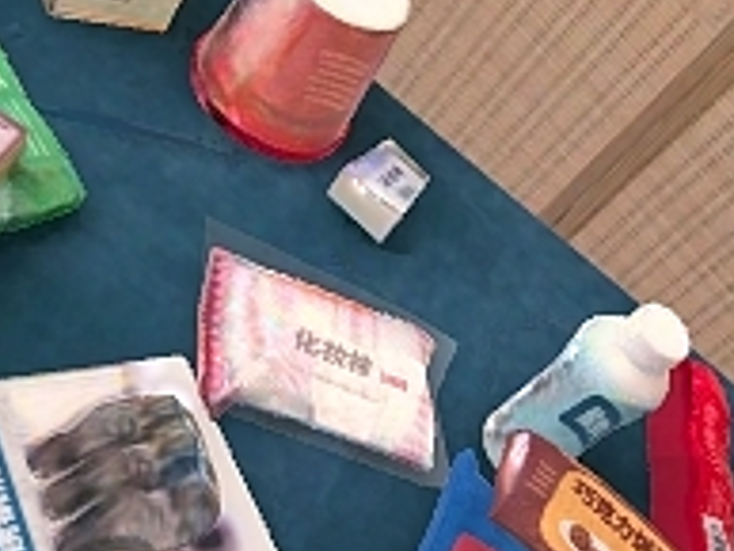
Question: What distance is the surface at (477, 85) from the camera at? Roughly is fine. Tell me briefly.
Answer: Somewhere near 183 centimeters.

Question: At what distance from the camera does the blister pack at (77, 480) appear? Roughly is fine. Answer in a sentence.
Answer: I'd estimate 60 centimeters.

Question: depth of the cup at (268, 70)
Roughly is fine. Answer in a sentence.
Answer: Its depth is about 77 centimeters.

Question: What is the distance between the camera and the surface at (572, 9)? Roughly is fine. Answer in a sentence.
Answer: I'd estimate 168 centimeters.

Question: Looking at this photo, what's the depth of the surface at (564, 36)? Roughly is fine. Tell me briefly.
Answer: Close to 170 centimeters.

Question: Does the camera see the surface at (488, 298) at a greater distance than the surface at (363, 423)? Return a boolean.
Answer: true

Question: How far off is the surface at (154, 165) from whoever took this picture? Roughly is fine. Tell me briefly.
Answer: Maybe 76 centimeters.

